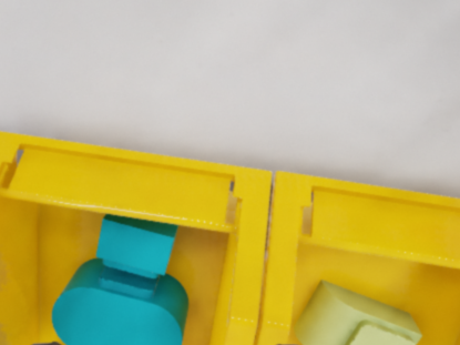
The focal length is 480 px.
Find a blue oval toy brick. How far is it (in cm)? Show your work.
Pixel: (125, 304)
Edge pixels: (57, 299), (184, 328)
Apparent span = sqrt((184 - 57)^2 + (328 - 299)^2) = 130 px
Real span: about 6.1 cm
Depth = focal length * real span / apparent span = 480 * 6.1 / 130 = 22.5 cm
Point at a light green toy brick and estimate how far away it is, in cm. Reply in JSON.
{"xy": [389, 335], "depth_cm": 22.0}
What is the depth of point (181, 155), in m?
0.226
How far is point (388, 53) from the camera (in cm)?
19.8
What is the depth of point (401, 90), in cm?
20.3
